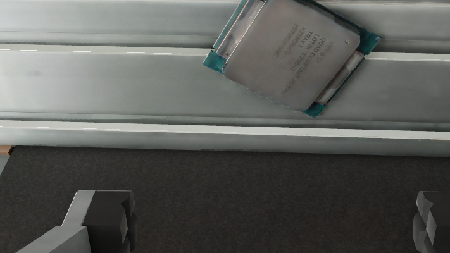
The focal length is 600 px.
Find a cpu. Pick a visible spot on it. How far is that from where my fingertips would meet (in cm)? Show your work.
Where the fingertips would meet: at (275, 206), depth ≈ 16.8 cm
Cpu: at (278, 45), depth ≈ 22.2 cm
Forward = object depth − fingertip depth = 22.2 − 16.8 = 5.4 cm
Right of the fingertips ≈ 0.3 cm
Down from the fingertips ≈ -5.2 cm
Total distance = √(forward² + right² + down²) = √(5.4² + 0.3² + (-5.2)²) = 7.5 cm
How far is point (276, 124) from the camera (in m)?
0.264
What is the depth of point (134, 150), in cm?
26.3
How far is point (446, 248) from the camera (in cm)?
15.1
